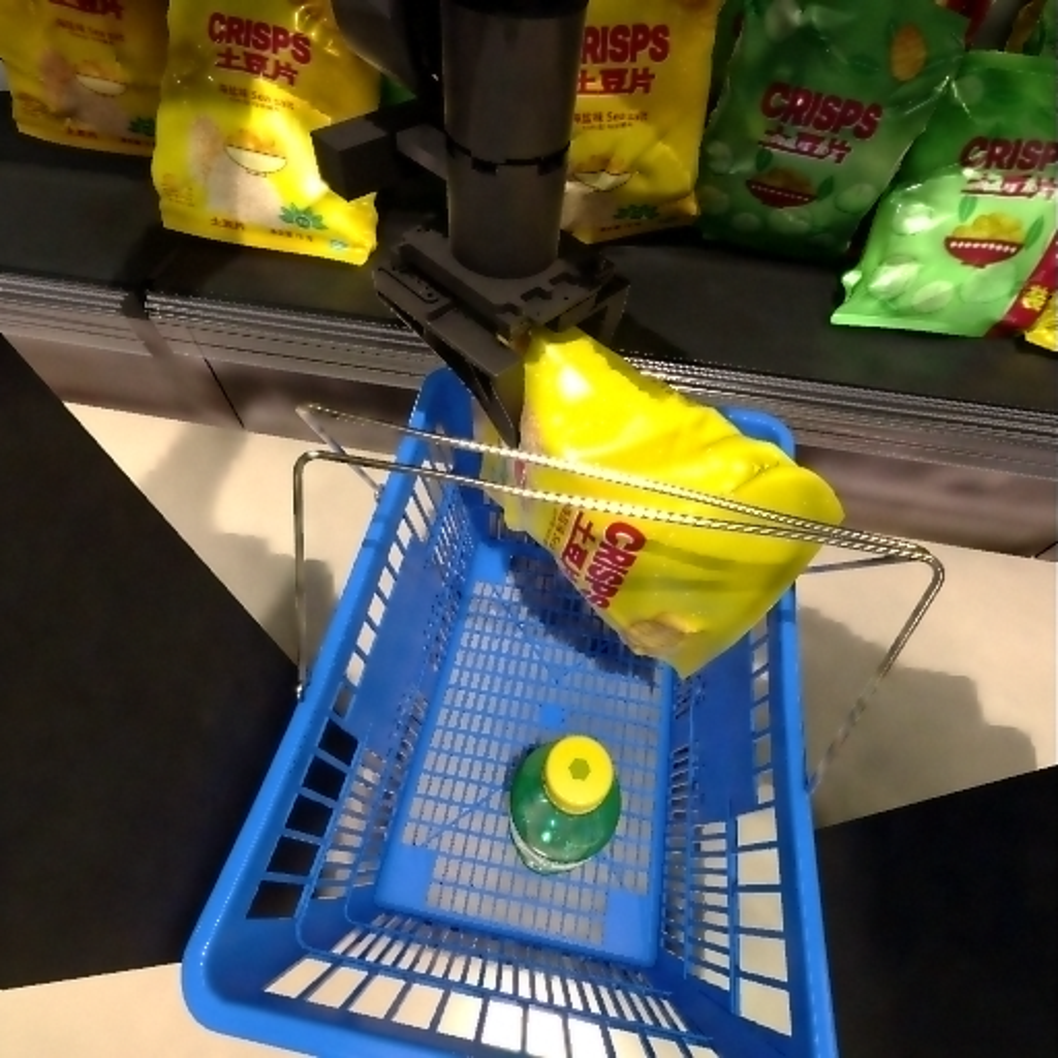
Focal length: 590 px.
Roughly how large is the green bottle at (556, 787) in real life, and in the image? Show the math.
True size: about 6.2 cm
Opposite edges: (542, 744), (582, 863)
Apparent size = sqrt((582 - 542)^2 + (863 - 744)^2) = 126 px
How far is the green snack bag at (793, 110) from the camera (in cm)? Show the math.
True size: about 13.9 cm
Opposite edges: (721, 89), (908, 144)
Apparent size = sqrt((908 - 721)^2 + (144 - 89)^2) = 195 px
Depth = focal length * true size / apparent size = 590 * 13.9 / 195 = 42.1 cm
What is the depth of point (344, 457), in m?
0.24
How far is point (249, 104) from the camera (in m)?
0.46
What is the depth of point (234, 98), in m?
0.46
